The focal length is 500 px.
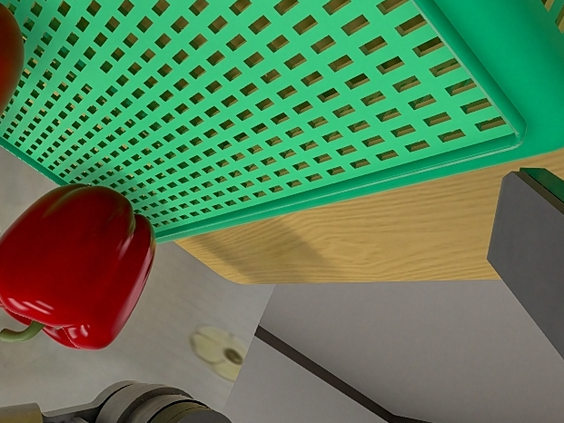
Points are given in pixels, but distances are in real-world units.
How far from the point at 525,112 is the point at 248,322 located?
59.7cm

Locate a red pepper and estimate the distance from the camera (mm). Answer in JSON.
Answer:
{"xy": [109, 251], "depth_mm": 241}

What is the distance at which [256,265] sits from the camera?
0.582 m

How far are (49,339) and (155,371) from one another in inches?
5.10

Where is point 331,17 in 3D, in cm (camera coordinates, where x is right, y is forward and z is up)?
(1.2, 12.5, 4.8)

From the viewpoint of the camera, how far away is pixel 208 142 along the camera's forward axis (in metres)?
0.197

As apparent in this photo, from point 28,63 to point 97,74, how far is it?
3.7 centimetres

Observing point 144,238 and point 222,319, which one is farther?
point 222,319

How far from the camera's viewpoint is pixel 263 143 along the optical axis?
0.183 m

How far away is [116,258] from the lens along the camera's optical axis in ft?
0.801

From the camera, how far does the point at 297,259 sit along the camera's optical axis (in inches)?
20.49

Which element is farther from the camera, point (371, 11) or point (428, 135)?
point (428, 135)

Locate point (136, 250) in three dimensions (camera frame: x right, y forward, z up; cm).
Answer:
(-7.4, 25.6, -2.0)

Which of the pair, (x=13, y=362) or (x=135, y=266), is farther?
(x=13, y=362)

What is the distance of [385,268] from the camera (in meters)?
0.459

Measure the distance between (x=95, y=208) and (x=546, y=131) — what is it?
19.6cm

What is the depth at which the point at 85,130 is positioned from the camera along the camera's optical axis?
231mm

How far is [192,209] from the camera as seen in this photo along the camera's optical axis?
0.257 m

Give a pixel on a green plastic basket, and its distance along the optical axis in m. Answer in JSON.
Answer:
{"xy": [545, 69], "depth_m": 0.117}
